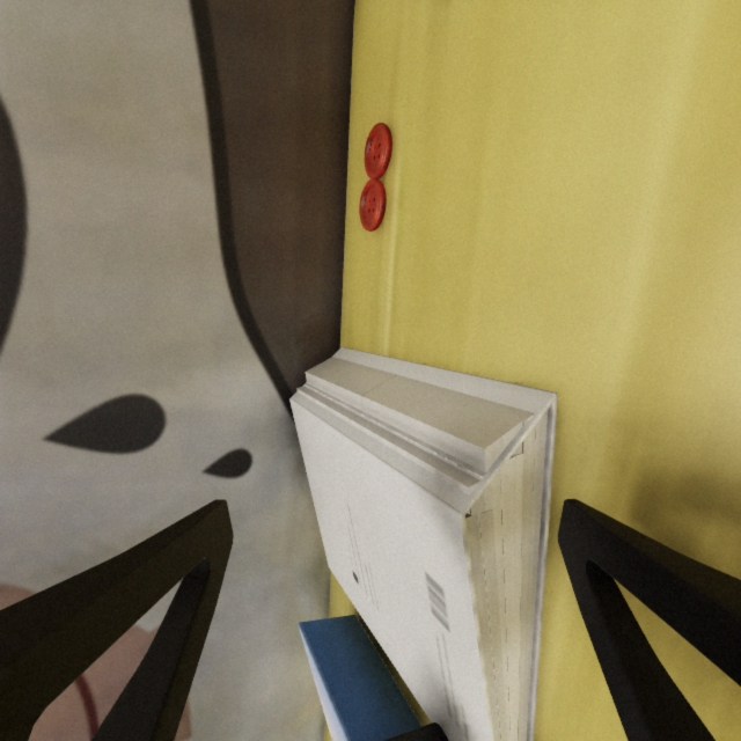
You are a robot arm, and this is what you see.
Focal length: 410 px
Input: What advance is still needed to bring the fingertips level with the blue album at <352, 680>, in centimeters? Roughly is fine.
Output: 7 cm
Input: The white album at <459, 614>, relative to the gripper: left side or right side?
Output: right
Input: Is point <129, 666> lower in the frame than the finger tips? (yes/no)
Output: yes
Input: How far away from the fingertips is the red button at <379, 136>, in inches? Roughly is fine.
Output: 8 in
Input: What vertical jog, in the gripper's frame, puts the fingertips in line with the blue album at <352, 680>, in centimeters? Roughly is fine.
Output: down 20 cm
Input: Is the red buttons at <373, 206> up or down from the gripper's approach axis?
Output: up
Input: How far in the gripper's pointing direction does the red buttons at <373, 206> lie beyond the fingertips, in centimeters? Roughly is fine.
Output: 17 cm
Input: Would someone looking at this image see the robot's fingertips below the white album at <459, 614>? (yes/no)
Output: no
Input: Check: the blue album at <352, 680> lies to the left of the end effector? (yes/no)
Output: yes
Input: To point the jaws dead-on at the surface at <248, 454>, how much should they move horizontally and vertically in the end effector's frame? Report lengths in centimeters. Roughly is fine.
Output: left 10 cm, down 9 cm
